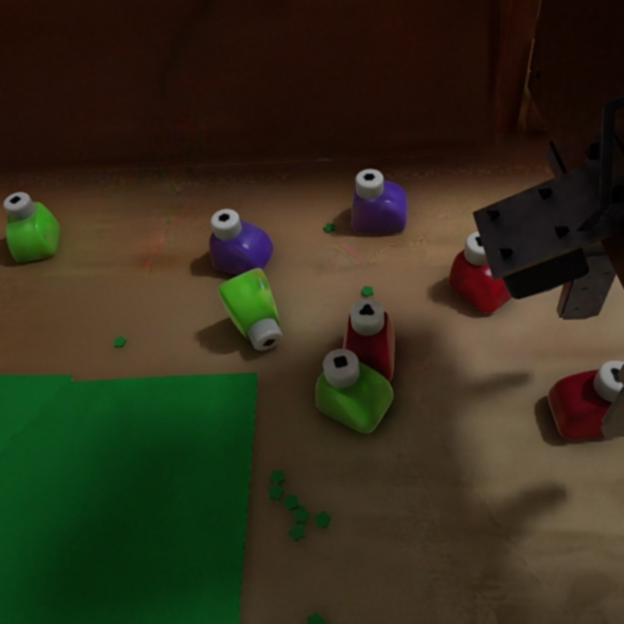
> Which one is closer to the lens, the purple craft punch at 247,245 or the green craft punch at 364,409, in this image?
green craft punch
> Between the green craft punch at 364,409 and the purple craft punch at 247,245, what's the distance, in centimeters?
11.7
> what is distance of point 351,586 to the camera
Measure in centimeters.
24.2
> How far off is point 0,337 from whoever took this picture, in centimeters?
33.9
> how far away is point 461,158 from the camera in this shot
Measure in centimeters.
38.7
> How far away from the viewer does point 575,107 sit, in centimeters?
18.8
